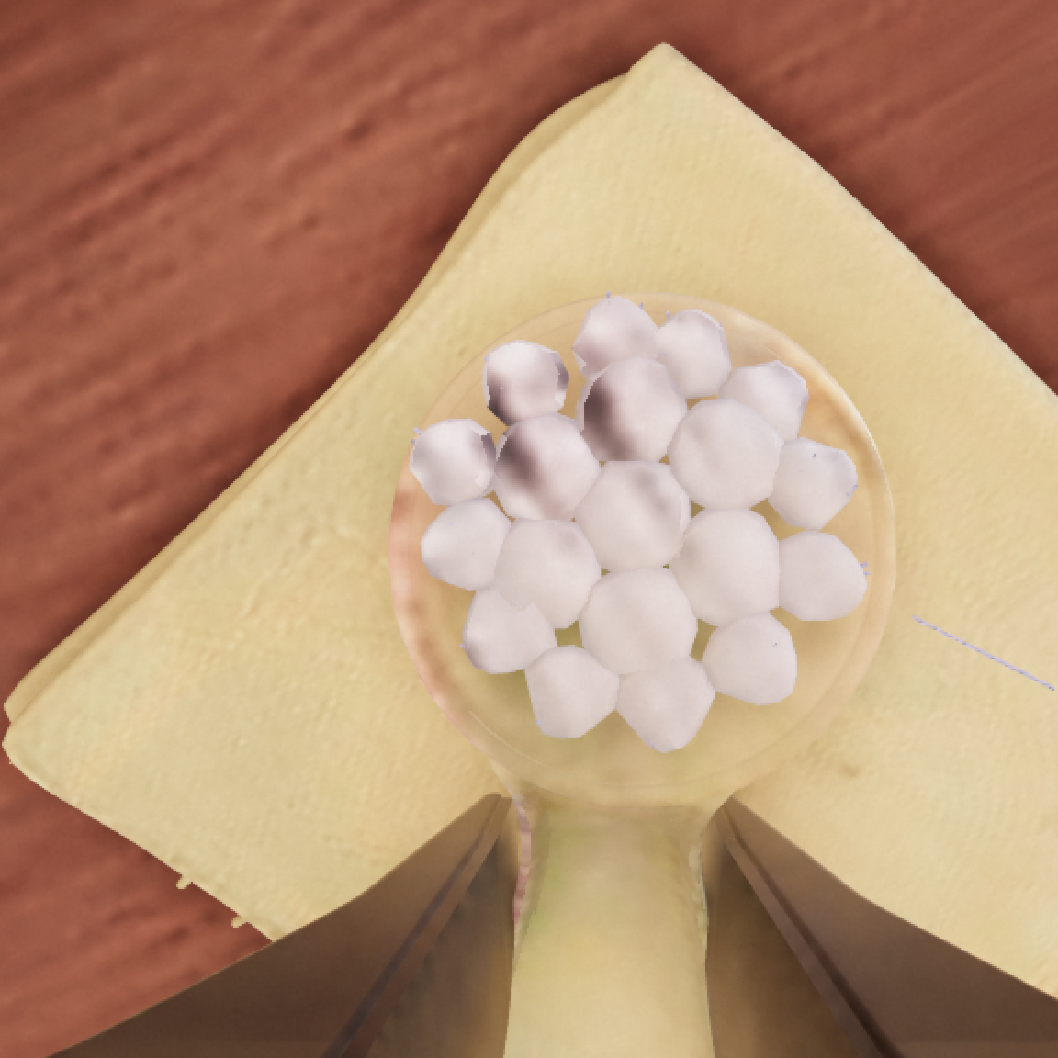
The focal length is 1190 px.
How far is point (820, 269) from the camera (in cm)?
12.2
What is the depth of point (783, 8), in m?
0.128
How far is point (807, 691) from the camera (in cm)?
9.2
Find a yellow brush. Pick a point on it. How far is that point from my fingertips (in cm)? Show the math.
Where the fingertips would meet: at (600, 829), depth ≈ 11.3 cm
Yellow brush: at (553, 500), depth ≈ 8.3 cm
Forward = object depth - fingertip depth = 8.3 - 11.3 = -3.0 cm
Right of the fingertips ≈ -0.3 cm
Down from the fingertips ≈ -3.4 cm
Total distance = √(forward² + right² + down²) = √((-3.0)² + (-0.3)² + (-3.4)²) = 4.5 cm
